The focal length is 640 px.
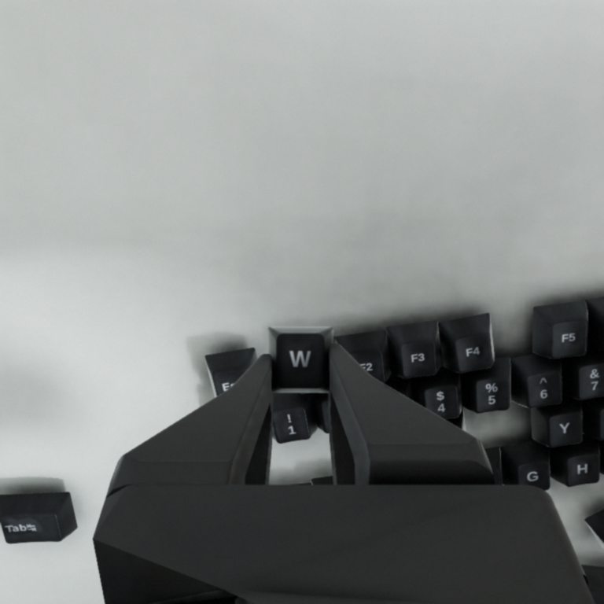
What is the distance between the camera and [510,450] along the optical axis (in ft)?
0.800

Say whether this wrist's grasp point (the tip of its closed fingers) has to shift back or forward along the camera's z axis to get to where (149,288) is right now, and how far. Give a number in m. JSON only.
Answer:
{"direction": "forward", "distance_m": 0.044}

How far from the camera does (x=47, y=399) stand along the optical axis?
24.0cm

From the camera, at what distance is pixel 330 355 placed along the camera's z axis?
6.45 inches

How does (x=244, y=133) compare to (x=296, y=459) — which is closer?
(x=244, y=133)

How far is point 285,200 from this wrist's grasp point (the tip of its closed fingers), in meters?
0.062

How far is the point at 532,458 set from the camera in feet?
0.786

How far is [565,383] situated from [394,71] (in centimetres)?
12.6

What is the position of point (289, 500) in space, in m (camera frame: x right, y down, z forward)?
(-0.002, 0.030, 0.098)

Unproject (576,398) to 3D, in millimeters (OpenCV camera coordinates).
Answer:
(98, 34, 229)

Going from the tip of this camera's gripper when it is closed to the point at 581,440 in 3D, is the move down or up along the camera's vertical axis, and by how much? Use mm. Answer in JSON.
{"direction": "down", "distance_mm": 32}

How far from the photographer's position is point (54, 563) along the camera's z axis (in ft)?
0.889

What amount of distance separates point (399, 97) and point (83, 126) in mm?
100

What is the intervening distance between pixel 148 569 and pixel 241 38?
0.509 feet

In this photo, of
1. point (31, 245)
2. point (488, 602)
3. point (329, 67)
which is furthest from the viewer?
point (31, 245)

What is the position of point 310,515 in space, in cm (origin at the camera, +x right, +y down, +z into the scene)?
(0.1, 3.2, 9.6)

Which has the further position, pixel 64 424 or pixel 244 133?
pixel 64 424

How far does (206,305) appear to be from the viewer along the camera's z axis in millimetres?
227

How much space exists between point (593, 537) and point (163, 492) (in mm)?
236

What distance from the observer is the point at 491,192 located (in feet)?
0.698

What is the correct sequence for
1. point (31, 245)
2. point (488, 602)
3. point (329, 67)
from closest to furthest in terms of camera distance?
point (488, 602) → point (329, 67) → point (31, 245)

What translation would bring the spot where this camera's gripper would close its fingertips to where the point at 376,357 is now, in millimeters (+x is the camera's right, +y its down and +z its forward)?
(26, 0, 40)

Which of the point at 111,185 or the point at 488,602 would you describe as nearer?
the point at 488,602

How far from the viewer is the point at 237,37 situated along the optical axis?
193 mm

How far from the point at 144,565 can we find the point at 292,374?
82mm

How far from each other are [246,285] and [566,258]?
112 mm

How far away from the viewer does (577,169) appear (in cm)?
21.0
